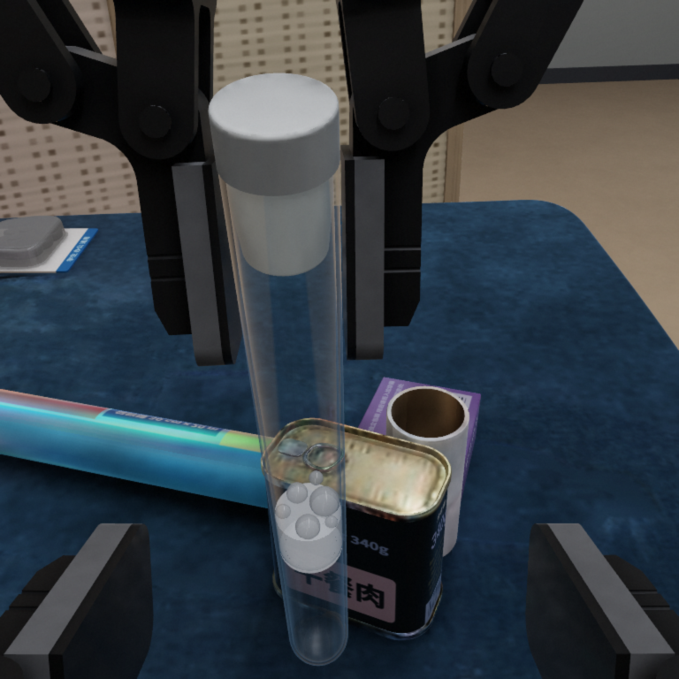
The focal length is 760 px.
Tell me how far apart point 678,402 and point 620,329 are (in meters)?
0.11

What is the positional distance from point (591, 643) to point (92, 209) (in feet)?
3.84

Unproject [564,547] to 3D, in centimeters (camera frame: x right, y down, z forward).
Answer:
(3.3, 3.0, 11.0)

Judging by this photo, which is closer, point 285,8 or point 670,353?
point 670,353

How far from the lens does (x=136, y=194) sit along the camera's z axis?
46.45 inches

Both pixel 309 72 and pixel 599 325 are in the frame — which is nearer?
pixel 599 325

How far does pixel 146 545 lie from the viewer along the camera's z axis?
12.1 centimetres

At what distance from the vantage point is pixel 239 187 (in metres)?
0.12

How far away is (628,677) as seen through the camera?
0.09 metres

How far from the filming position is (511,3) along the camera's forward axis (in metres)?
0.12

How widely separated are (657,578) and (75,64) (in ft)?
1.40

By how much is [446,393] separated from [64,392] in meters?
0.33

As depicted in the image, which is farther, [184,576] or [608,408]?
[608,408]

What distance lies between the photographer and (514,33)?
0.390 feet

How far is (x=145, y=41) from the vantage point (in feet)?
0.39

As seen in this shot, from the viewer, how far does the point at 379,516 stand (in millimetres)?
360

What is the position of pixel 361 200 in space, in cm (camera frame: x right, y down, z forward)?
(0.4, -2.4, 12.8)
